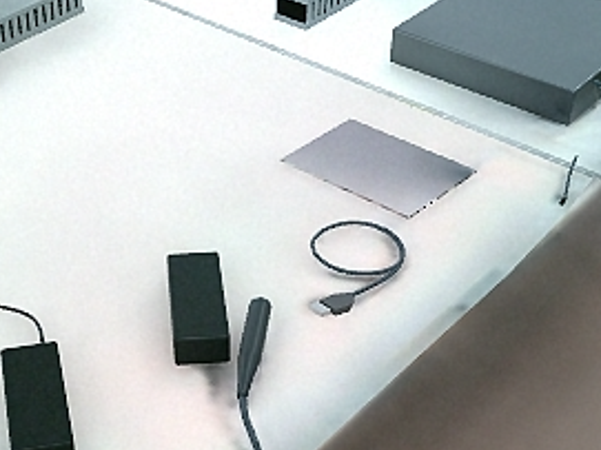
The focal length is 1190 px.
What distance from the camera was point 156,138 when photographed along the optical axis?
1.196 metres

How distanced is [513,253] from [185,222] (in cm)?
29.4

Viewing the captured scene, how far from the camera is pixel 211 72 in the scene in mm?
1311

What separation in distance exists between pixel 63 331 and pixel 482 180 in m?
0.435

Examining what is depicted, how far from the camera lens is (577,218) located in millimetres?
1071

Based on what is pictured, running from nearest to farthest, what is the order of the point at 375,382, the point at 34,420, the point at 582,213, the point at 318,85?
1. the point at 34,420
2. the point at 375,382
3. the point at 582,213
4. the point at 318,85

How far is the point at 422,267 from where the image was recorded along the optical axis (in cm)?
103.8

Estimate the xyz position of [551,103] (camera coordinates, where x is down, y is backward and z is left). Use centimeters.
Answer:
(-12.4, -123.3, -25.5)

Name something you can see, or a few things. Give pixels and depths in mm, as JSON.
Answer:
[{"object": "black power adapter", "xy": [207, 298], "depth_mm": 949}, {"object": "large grey box", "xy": [528, 49], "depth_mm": 1280}]

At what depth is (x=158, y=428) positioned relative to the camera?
87.0 cm

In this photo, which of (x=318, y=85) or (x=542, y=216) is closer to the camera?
(x=542, y=216)

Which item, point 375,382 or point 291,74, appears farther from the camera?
point 291,74

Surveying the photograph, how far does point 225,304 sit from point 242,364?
0.064 meters

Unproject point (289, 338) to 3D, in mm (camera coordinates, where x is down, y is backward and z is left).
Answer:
(91, -957, 9)

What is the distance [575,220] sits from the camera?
1.068 meters

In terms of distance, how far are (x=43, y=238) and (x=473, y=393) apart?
0.409 metres

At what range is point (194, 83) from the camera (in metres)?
1.290

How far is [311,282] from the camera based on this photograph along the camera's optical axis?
1.016 meters
